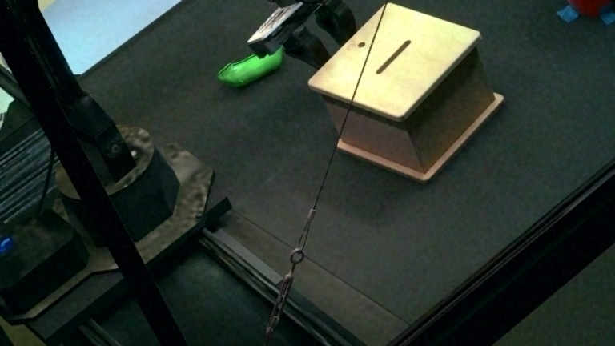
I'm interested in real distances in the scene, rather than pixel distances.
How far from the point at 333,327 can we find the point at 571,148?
13.49 inches

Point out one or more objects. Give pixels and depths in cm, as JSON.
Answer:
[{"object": "blue tape", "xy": [566, 12], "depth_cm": 271.5}]

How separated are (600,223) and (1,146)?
838mm

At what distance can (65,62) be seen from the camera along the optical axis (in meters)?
2.50

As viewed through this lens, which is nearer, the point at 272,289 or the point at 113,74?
the point at 272,289

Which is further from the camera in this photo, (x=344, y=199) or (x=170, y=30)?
(x=170, y=30)

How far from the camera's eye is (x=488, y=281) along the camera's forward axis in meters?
2.42

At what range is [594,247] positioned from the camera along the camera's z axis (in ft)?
8.28

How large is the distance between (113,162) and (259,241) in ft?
0.63

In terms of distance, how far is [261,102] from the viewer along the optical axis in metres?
2.78

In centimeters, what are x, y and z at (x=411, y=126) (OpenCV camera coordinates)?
(11.7, -5.3, 253.4)

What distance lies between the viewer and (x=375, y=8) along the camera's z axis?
2.84 m

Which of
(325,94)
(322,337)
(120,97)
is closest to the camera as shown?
(322,337)

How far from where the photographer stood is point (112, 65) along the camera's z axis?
2943mm

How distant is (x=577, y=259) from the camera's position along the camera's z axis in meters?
2.52

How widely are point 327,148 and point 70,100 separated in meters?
0.33

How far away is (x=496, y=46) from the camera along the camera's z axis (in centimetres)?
271.3

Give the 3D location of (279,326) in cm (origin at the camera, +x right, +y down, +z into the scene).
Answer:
(-3.1, 17.0, 249.4)
